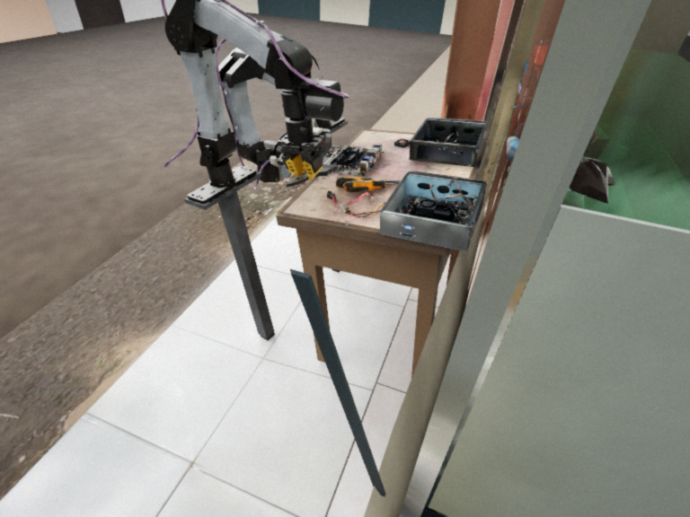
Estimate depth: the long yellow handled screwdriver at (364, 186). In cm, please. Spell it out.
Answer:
One hundred three centimetres
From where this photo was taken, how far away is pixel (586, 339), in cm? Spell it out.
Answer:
Forty-four centimetres
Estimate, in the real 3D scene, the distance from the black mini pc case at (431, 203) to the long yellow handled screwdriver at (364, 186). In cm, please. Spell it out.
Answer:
Twenty-one centimetres
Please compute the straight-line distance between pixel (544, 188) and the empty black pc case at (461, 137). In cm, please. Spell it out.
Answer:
One hundred nine centimetres
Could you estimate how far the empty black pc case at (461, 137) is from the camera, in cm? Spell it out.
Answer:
One hundred twenty-six centimetres
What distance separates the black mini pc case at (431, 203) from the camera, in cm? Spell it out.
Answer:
Ninety centimetres
